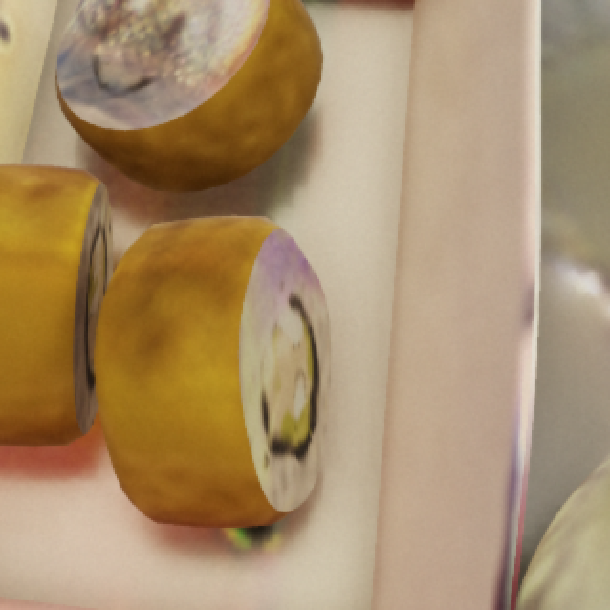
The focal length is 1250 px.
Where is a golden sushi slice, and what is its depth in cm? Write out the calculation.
Position in the image: (238, 421)
Opposite edges: (212, 216), (212, 527)
Size in pixels = 527 - 216 = 311 px
Actual size ≈ 4.3 cm
Depth = focal length × actual size / size in pixels = 1250 × 4.3 / 311 = 17.3 cm
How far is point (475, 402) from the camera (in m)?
0.176
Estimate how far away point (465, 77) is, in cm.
20.7
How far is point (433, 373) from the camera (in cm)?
19.6
